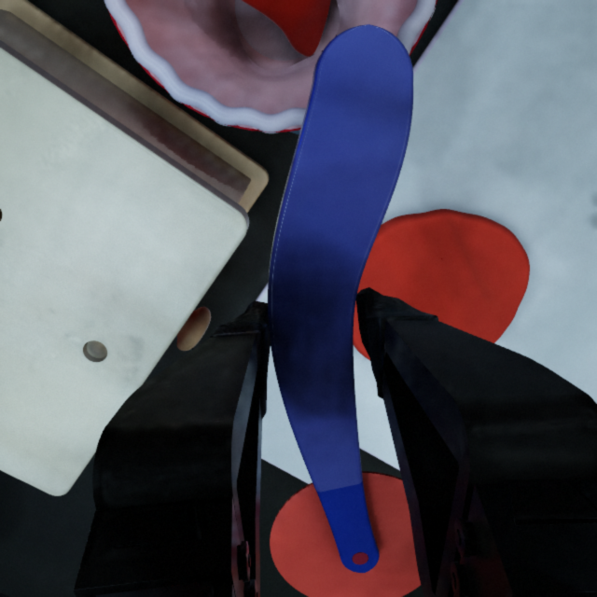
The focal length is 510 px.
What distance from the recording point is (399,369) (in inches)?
4.30

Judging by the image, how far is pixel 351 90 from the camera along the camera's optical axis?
0.115 m

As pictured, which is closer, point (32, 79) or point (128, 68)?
point (32, 79)

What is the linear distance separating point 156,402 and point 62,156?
11.7 cm

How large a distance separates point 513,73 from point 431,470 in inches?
8.67

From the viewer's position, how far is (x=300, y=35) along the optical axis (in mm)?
234

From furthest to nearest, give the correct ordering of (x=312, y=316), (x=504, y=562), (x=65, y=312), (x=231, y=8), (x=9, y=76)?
1. (x=231, y=8)
2. (x=65, y=312)
3. (x=9, y=76)
4. (x=312, y=316)
5. (x=504, y=562)

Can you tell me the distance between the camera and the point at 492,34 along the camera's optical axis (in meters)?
0.246

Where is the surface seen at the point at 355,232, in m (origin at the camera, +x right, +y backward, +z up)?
(0.014, -0.127, 0.016)

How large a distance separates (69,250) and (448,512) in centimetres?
14.6

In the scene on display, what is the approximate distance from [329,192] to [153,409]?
0.068 metres

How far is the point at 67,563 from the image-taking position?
0.378 m

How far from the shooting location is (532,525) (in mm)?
66

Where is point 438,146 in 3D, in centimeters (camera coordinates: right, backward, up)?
(7.2, -26.5, 7.8)

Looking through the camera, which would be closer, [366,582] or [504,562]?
[504,562]

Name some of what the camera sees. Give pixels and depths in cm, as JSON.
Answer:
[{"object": "toy cutter", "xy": [344, 209], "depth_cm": 12.5}]

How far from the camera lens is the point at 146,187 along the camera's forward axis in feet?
0.560

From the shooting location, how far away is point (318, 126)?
0.118 metres
